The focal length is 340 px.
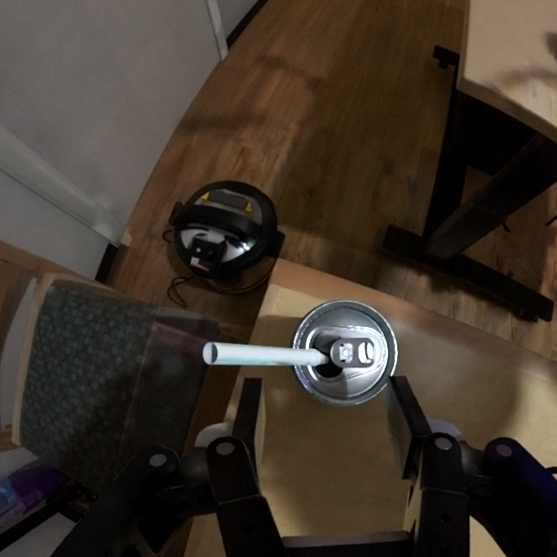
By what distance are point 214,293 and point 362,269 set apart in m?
0.470

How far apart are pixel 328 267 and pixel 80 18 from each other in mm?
1007

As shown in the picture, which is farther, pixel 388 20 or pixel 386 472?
pixel 388 20

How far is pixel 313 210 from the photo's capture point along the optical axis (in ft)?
3.650

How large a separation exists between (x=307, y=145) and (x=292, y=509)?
1.154 metres

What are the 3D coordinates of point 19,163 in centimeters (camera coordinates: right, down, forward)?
(-58.2, -28.3, 59.6)

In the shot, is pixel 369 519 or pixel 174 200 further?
pixel 174 200

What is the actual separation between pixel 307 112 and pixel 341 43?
483 millimetres

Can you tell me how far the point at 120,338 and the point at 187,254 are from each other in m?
0.334

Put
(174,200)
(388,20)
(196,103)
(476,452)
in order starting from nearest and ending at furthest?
(476,452) < (174,200) < (196,103) < (388,20)

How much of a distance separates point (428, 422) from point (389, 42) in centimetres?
174.1

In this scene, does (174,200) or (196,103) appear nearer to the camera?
(174,200)

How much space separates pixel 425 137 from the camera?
3.822ft

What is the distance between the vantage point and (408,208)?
1.099 metres

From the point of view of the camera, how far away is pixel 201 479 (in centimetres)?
8.0

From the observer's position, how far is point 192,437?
0.969 meters

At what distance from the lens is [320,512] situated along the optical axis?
0.237 metres

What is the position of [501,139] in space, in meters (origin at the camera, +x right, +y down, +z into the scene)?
(0.751, -0.517, 0.953)

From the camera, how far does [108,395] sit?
0.551 meters

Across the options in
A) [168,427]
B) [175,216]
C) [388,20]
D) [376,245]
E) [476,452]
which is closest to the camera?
[476,452]

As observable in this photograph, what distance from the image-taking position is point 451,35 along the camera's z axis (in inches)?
52.04

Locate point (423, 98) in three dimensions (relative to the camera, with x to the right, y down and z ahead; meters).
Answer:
(0.580, -0.774, 1.213)

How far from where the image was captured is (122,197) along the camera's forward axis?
106.1cm
